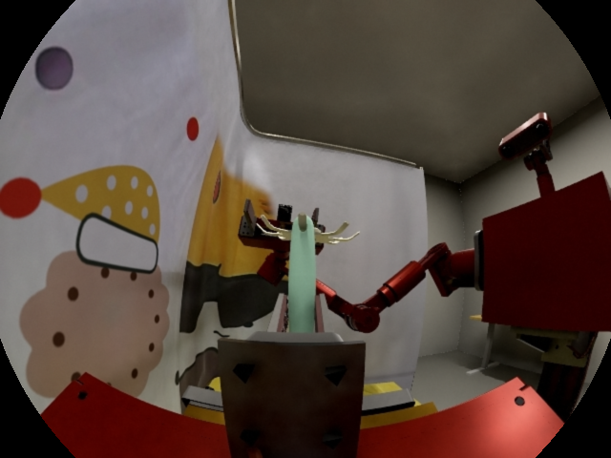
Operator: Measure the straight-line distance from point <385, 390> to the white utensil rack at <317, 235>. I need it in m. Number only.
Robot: 0.684
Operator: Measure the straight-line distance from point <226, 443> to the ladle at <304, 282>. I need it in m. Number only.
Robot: 0.124
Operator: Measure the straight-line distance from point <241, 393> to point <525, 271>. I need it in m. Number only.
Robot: 0.465
